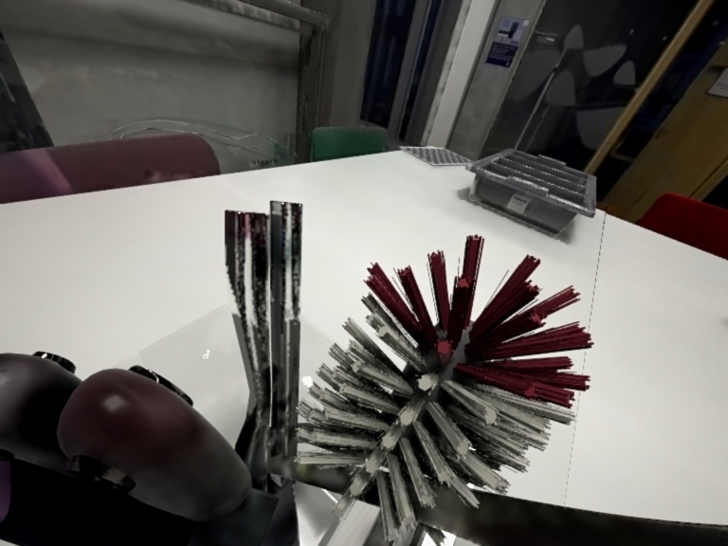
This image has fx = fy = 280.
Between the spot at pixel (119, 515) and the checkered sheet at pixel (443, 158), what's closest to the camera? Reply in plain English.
Out of the spot at pixel (119, 515) and the checkered sheet at pixel (443, 158), closest to the camera is the spot at pixel (119, 515).
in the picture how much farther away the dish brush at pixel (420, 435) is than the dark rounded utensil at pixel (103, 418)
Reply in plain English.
Relative to the dark rounded utensil at pixel (103, 418), the dish brush at pixel (420, 435) is further back by 2.6 cm.
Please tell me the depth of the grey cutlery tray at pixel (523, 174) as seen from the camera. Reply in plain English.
Seen from the camera, the grey cutlery tray at pixel (523, 174) lies at a depth of 78.6 cm.
